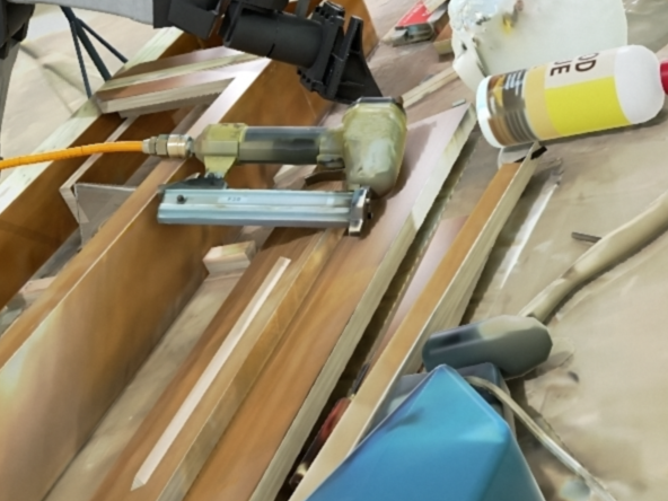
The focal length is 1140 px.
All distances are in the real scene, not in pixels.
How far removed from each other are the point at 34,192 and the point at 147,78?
0.734 feet

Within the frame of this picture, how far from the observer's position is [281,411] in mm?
926

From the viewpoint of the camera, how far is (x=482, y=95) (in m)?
1.16

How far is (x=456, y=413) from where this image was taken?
738 mm

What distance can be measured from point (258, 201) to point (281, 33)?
24.7 centimetres

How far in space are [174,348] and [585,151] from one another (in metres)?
0.46

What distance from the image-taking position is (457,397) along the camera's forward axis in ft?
2.47

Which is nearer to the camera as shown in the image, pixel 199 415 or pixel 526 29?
pixel 199 415

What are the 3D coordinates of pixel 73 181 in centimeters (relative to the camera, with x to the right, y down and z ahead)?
(-33.8, -9.0, 147.5)

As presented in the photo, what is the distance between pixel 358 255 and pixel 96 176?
1.789 feet

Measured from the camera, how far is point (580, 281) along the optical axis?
3.073 ft

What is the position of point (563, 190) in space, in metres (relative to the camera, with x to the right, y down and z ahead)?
(0.218, -0.057, 1.080)

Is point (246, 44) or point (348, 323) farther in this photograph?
point (246, 44)

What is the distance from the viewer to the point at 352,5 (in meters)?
1.58

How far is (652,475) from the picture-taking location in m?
0.74

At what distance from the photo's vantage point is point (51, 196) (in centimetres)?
145.9
